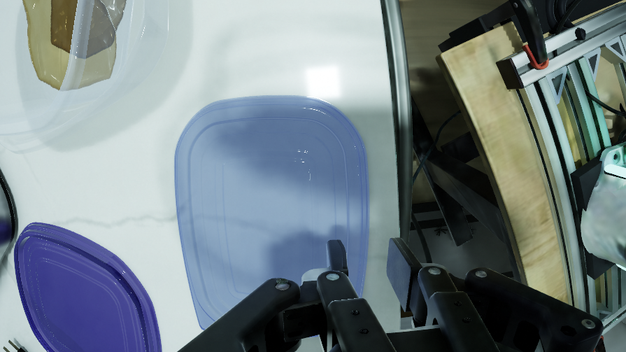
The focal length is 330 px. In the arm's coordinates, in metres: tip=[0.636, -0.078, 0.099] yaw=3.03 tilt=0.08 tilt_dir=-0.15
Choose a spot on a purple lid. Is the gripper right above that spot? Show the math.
Purple lid: at (96, 341)
Spot straight below the gripper: (359, 237)
Error right in the picture ~ -0.226 m
Error up in the picture ~ -0.116 m
Picture right, in the arm's axes = (cos(yaw), sin(yaw)) = (cos(3.03), sin(3.03)) = (-0.994, 0.111)
Picture up, in the arm's axes = (-sin(yaw), cos(yaw)) = (-0.111, -0.994)
Move = error right * picture right + error up * picture up = -0.226 * (-0.994, 0.111) + (-0.116) * (-0.111, -0.994) = (0.238, 0.090) m
Goal = tip + move = (0.636, -0.078) + (0.238, 0.090) = (0.874, 0.012) m
Length of the move = sqrt(0.238**2 + 0.090**2) = 0.254 m
Lined up (within 0.02 m)? 0.254 >= 0.02, so no
